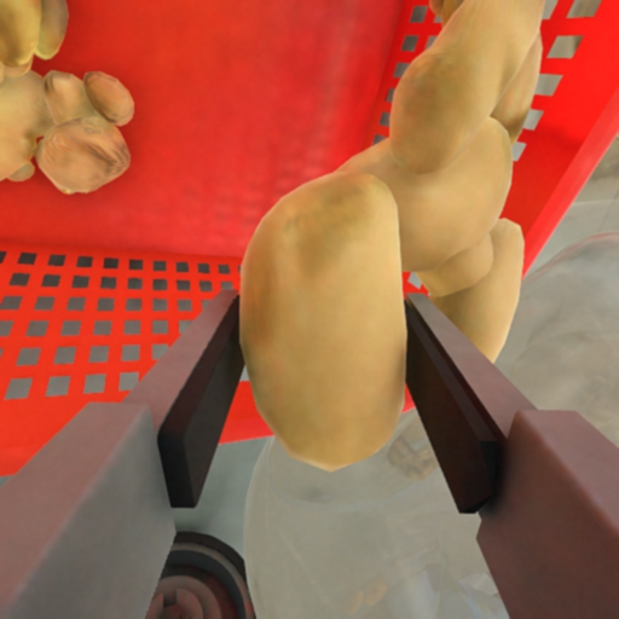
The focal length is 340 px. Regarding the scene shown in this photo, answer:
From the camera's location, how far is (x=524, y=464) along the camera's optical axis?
35 millimetres

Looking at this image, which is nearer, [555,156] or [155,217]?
[555,156]

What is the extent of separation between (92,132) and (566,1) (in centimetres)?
15.5

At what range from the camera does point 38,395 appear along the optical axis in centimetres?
11.0

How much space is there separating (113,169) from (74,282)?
0.223ft

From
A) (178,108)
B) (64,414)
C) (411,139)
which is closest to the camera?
(411,139)

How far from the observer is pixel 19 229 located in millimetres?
149

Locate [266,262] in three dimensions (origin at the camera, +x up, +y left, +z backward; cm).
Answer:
(0.8, 0.8, -6.1)

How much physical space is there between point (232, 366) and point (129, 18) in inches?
5.53

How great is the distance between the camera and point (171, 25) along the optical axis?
0.129m

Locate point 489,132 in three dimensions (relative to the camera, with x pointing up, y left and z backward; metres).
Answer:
(0.036, -0.036, -0.069)

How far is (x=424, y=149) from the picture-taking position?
0.205ft

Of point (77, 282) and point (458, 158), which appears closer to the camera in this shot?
point (458, 158)

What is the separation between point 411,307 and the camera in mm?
75

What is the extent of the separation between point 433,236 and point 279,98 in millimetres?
121

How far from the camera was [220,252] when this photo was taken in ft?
0.612

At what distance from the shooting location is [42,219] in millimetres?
150
